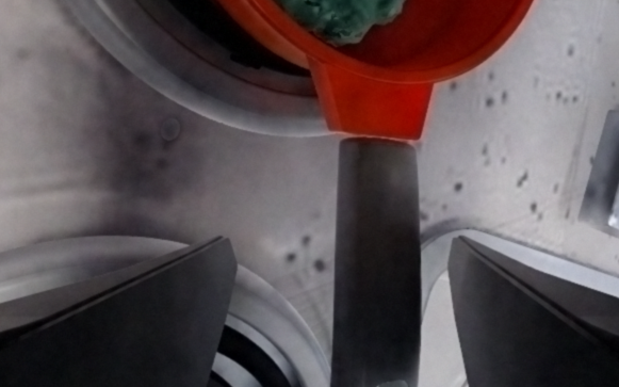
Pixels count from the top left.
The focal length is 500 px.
nearer of the spot at (280,227) and the spot at (598,44) = spot at (280,227)
spatial distance the spot at (255,62) to the spot at (280,227) (centimeters) = 4.9
the spot at (528,372) camera distance (centimeters) = 6.3
deeper object, the spot at (255,62) vs the spot at (580,264) = spot at (580,264)
the spot at (508,64) distance from viewpoint (centimeters) = 17.7
est. distance the spot at (598,44) to the spot at (580,264) (centimeters) = 9.3
sensor-to-spot at (2,197) distance (centimeters) = 12.3
